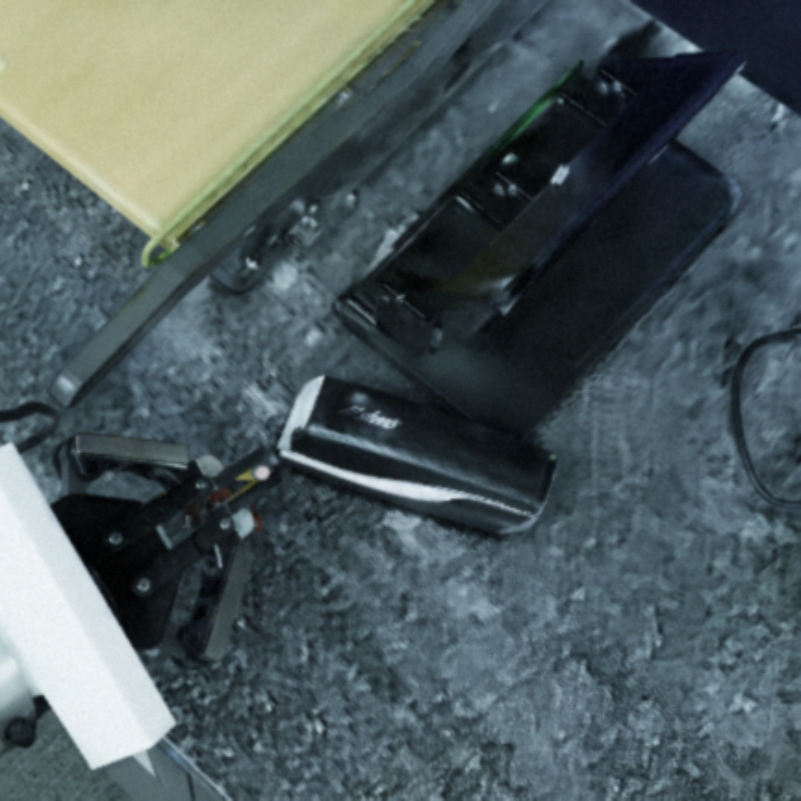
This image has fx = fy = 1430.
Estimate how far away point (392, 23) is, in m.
0.967
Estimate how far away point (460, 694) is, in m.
0.842
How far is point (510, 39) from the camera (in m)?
1.038
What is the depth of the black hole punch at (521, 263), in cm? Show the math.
True size ~ 27.5 cm
Endpoints: (413, 382), (716, 52)
Size in the image = sqrt((716 - 413)**2 + (382 - 52)**2) = 448 px
Depth = focal length * true size / size in the image = 1430 * 27.5 / 448 = 87.8 cm
